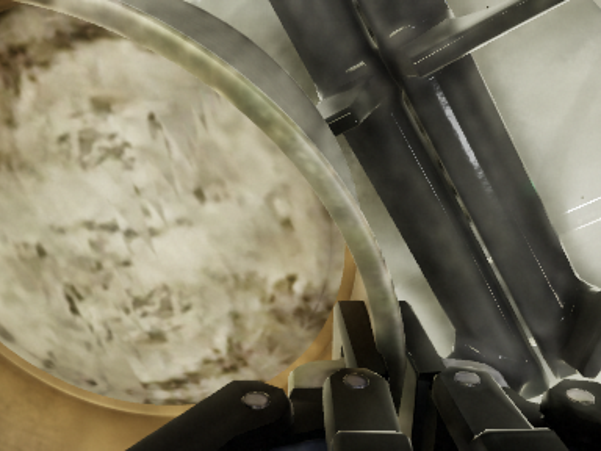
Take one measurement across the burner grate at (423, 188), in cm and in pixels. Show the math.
Actual size ≈ 2.2 cm
Edges: (385, 208), (445, 177)
Apparent size = √((445 − 385)² + (208 − 177)²) = 68 px
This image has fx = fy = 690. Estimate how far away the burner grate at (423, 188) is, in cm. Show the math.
Distance from the camera = focal length × actual size ÷ apparent size = 690 × 2.2 ÷ 68 = 22.3 cm
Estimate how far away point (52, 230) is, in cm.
20.5
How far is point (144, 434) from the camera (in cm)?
22.6
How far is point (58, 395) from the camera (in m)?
0.232
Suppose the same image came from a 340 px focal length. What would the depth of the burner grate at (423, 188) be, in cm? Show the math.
Distance from the camera = focal length × actual size ÷ apparent size = 340 × 2.2 ÷ 68 = 11.0 cm
